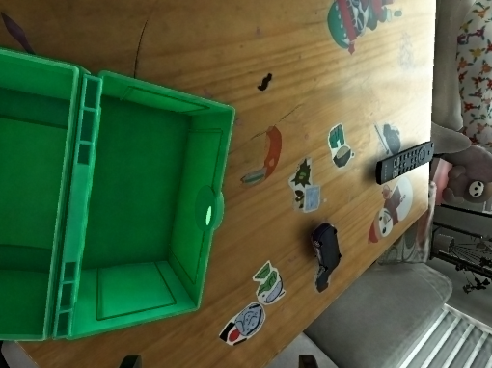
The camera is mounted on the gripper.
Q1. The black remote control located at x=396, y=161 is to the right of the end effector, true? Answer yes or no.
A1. yes

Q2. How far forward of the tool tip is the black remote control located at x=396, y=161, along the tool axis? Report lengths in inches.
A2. 10.4

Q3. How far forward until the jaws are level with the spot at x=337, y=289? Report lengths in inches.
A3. 9.9

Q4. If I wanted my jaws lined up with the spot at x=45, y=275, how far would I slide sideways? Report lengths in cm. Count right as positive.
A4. -11.2

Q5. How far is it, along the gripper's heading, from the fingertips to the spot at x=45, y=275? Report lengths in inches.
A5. 1.6

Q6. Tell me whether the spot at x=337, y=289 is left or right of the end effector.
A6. right

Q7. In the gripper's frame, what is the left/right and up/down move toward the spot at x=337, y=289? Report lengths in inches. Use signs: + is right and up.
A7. 6.3, -4.8

